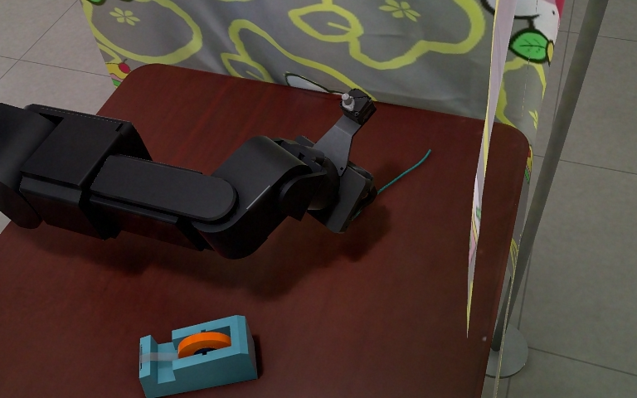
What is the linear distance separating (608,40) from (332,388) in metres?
1.89

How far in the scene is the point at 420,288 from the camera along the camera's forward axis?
71.7 centimetres

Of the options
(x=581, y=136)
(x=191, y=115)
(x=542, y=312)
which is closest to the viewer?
(x=191, y=115)

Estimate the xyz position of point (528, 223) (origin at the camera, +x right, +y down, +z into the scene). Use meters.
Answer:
(0.355, 0.041, 1.096)

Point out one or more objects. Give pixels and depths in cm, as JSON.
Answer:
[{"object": "blue tape dispenser", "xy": [225, 370], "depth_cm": 63.5}]

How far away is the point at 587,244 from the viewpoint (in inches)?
63.89

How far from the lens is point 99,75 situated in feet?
7.22

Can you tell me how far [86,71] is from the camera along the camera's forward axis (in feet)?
7.27

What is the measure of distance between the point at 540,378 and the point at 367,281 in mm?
856

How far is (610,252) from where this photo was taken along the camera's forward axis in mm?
1602

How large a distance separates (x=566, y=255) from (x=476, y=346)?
1.04 meters

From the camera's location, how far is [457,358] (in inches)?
26.03

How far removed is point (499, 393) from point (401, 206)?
0.78 meters

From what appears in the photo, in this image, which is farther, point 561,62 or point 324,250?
point 561,62

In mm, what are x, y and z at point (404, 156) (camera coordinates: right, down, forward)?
(112, -56, 847)

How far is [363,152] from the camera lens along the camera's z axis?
2.812 feet

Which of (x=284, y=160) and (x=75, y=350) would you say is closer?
(x=284, y=160)

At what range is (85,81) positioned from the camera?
2.18 metres
